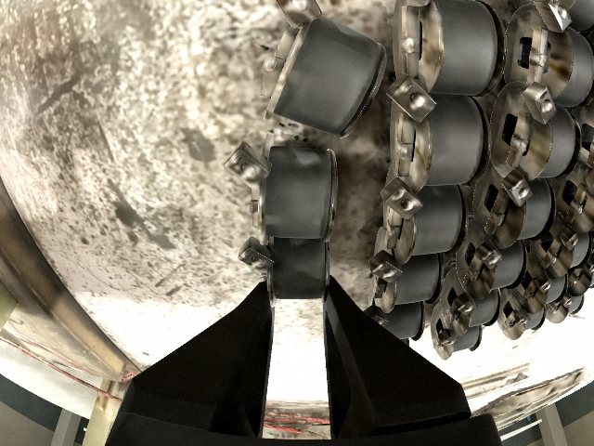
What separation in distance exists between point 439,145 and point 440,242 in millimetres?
34

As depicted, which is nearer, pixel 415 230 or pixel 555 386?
pixel 415 230

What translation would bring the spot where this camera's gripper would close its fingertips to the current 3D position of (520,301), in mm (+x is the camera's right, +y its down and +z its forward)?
(133, 21, 13)

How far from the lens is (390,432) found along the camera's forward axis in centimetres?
3.8

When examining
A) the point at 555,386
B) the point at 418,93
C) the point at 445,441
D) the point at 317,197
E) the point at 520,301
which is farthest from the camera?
the point at 555,386

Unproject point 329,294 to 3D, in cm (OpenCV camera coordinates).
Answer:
(1.1, 2.4, 9.4)

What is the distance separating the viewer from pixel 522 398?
0.330 meters

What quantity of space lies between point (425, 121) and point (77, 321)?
0.891 ft

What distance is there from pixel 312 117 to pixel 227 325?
5.6cm

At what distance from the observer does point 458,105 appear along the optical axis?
64mm

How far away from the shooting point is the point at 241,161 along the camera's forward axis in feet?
0.228

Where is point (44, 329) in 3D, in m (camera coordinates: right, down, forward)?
(-0.223, 0.094, 0.168)

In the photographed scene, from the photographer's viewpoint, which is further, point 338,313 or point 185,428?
point 338,313

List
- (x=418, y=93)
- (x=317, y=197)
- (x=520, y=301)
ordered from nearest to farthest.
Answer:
(x=418, y=93), (x=317, y=197), (x=520, y=301)

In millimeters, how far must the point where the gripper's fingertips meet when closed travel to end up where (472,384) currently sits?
311

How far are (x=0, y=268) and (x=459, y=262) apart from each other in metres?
0.289

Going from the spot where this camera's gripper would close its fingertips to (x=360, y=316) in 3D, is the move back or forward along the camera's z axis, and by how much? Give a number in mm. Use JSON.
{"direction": "back", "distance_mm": 42}

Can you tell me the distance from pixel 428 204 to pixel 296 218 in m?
0.041

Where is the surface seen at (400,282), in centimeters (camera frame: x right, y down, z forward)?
(3.8, 2.2, 9.9)

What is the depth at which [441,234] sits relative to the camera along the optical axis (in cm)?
8.4

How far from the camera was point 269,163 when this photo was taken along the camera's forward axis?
2.93 inches

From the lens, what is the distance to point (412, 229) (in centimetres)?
7.9

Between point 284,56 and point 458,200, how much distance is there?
0.067 metres

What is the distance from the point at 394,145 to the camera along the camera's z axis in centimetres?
9.0

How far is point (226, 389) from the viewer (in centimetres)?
4.7

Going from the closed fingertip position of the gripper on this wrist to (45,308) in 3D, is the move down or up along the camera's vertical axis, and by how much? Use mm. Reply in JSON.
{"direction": "down", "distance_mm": 38}
